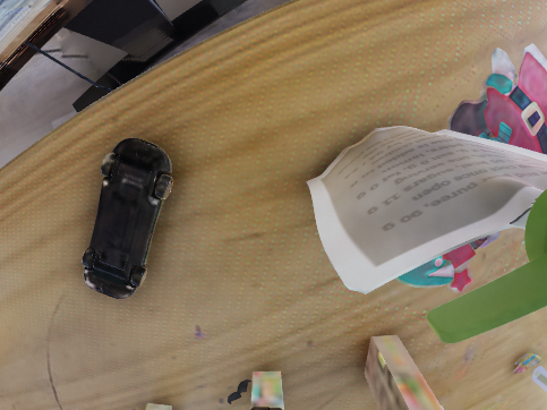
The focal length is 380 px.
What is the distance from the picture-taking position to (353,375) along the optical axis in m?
0.19

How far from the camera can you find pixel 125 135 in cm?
15.6

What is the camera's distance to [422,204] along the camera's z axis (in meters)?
0.08

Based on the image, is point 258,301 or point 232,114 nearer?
point 232,114

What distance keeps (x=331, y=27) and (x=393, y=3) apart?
0.03 m

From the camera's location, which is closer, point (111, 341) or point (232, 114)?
point (232, 114)

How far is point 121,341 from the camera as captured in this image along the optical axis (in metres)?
0.18

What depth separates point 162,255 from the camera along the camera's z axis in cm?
16.9

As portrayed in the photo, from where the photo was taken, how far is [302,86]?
0.15 meters

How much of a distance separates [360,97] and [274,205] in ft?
0.20

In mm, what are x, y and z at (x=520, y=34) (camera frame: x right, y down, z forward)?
(126, -86, 150)

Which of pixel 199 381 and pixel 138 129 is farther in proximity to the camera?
pixel 199 381

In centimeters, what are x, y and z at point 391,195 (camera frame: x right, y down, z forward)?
(2.9, -0.2, 9.0)

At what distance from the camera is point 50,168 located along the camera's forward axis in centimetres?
15.8

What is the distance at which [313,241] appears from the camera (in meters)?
0.17

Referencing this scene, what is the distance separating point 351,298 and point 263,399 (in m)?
0.06

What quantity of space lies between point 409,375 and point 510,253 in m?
0.09
